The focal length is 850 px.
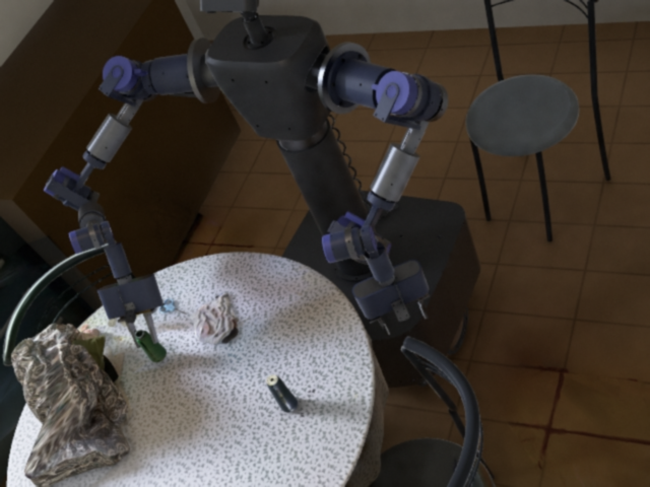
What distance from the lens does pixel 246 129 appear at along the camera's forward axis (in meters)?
4.084

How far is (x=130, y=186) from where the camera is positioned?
3.373 meters

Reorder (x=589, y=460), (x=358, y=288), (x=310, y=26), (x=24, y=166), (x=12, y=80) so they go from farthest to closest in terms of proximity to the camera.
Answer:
1. (x=12, y=80)
2. (x=24, y=166)
3. (x=589, y=460)
4. (x=310, y=26)
5. (x=358, y=288)

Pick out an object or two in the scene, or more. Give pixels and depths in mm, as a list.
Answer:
- dark thread spool [275,389]: 2020 mm
- chair [57,270]: 2576 mm
- patterned cloth [52,380]: 2141 mm
- green thread cone [159,354]: 2289 mm

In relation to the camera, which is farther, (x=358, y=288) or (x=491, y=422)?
(x=491, y=422)

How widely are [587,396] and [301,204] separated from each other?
1487mm

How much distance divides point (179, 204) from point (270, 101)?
160.8 cm

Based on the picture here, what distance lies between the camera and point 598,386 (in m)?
2.677

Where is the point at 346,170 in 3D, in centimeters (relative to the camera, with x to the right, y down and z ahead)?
(6.3, -21.1, 246.0)

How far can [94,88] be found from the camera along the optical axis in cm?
315.1

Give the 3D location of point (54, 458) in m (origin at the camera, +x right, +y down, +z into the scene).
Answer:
(-0.685, 0.543, 2.146)

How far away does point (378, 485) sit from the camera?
2173 millimetres

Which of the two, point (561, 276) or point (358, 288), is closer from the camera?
point (358, 288)

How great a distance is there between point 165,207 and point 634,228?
186.7 cm

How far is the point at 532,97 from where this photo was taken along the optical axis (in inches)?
113.85

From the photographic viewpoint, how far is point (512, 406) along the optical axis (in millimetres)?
2726

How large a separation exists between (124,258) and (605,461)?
1.519 meters

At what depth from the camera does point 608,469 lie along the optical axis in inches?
98.46
